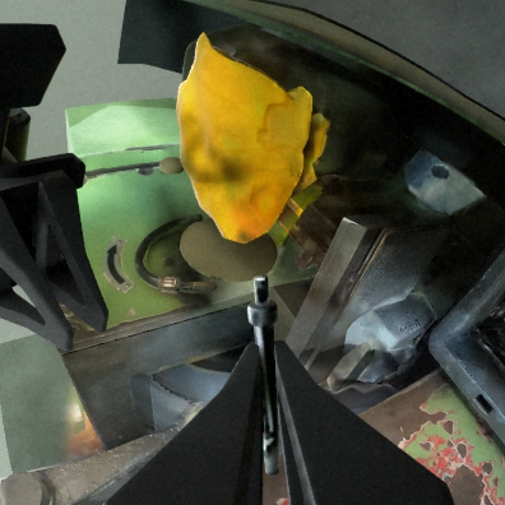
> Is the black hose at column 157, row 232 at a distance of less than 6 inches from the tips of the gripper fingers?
nope
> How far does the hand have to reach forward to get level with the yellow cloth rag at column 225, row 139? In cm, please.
That'd be 22.3 centimetres.
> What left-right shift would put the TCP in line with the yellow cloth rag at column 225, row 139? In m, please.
Approximately 0.026 metres to the left.
